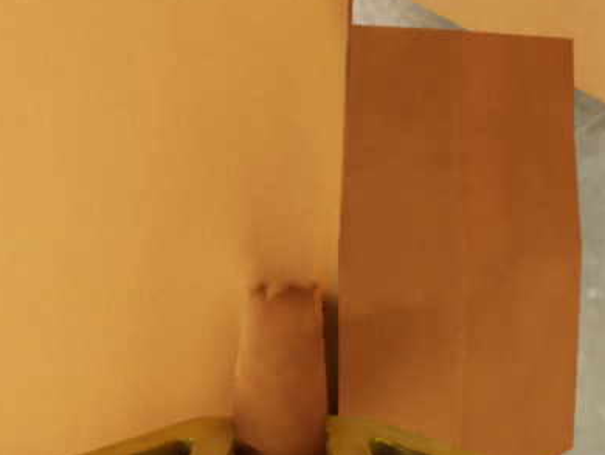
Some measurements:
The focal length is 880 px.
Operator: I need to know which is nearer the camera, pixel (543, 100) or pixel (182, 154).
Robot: Comparing how far pixel (543, 100) and pixel (182, 154) are from the camera, the nearer is pixel (182, 154).
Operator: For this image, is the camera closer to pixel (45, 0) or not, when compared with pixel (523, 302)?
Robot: Yes
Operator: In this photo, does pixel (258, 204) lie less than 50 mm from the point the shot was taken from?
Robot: No
